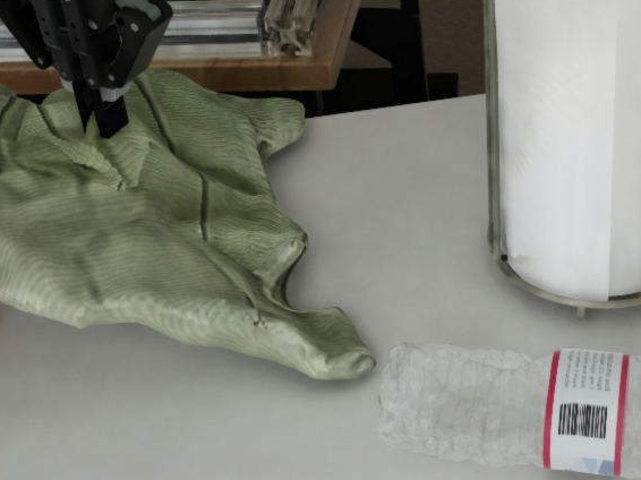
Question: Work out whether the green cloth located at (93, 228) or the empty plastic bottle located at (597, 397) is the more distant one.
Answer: the green cloth

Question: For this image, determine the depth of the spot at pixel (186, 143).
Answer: about 809 mm

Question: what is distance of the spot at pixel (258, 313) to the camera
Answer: about 682 mm

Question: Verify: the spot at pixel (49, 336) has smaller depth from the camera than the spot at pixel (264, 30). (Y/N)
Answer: Y

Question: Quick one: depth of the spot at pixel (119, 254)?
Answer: about 697 mm

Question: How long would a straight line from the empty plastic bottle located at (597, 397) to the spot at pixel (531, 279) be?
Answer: about 148 mm

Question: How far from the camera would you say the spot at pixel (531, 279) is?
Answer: about 719 mm

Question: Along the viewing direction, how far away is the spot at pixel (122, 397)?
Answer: about 701 mm

